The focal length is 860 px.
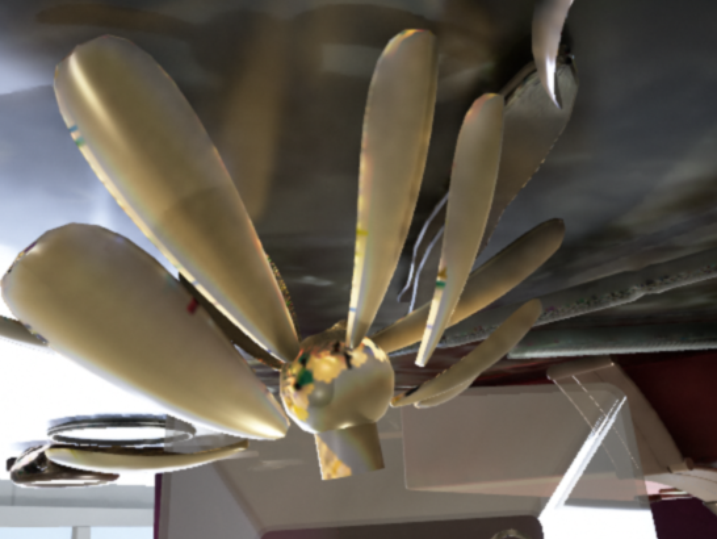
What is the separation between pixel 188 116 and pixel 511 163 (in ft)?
0.10

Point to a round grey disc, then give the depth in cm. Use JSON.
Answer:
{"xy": [142, 430], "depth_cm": 23.7}

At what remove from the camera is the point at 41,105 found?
6.9 centimetres

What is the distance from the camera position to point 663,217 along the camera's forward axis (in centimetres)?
10.0

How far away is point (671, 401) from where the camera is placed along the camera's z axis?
0.569 feet

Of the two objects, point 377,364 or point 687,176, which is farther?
point 687,176

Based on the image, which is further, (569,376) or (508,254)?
(569,376)

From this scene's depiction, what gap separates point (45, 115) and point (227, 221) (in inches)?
0.82

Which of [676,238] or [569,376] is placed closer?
[676,238]

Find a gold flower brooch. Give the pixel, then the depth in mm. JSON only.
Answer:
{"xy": [101, 287], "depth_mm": 51}

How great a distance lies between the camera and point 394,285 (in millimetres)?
122

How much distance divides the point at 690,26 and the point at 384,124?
2.4cm

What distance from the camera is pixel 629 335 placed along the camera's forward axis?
0.15 m

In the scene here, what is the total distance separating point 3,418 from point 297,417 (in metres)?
0.17

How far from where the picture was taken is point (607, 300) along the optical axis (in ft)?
0.37

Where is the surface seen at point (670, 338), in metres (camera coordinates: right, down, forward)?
(0.052, 0.012, 0.146)

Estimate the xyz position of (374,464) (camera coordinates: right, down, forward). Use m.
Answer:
(0.001, 0.015, 0.065)

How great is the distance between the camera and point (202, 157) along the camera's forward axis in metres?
0.06

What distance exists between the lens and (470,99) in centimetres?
7.1

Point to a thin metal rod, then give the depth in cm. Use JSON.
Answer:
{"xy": [690, 339], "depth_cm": 14.6}
